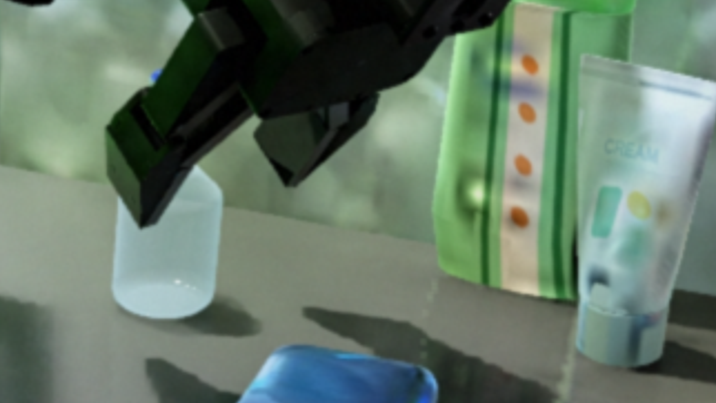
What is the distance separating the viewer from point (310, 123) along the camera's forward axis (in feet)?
3.014

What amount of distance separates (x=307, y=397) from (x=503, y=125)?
6.96 inches

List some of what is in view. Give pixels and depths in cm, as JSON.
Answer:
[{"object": "cream tube", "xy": [654, 154], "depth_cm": 90.9}]

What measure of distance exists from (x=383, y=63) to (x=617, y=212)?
0.406 ft

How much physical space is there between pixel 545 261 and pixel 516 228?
18 millimetres

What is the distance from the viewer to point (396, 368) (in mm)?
867

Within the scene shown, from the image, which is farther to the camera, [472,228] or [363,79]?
[472,228]

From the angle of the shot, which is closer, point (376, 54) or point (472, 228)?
point (376, 54)

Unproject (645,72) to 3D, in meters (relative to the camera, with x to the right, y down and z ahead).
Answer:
(0.107, -0.048, 0.905)

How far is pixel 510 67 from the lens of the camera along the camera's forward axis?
0.958 m

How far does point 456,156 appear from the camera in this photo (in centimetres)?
98.2

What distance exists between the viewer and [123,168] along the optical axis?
87.0 cm

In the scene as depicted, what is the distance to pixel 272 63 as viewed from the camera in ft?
2.673

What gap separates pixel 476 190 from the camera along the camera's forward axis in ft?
3.220

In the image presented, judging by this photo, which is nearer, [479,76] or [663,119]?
[663,119]

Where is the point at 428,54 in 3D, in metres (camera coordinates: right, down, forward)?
(0.025, -0.053, 0.867)

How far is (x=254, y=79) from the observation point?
82.3 centimetres

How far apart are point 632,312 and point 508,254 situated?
76 mm
